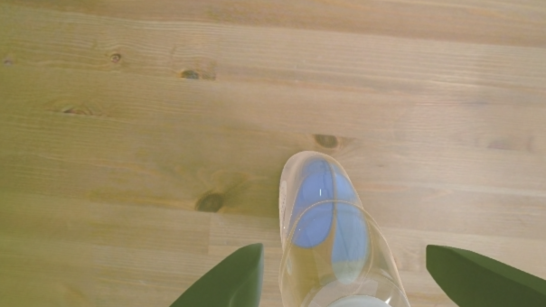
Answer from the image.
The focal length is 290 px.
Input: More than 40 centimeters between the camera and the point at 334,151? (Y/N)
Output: N
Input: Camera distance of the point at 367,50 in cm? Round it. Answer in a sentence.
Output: The point at 367,50 appears at a camera distance of 30 centimeters.
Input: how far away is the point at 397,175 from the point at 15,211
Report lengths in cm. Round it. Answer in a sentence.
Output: The 3D distance between the point at 15,211 and the point at 397,175 comes to 41 centimeters.
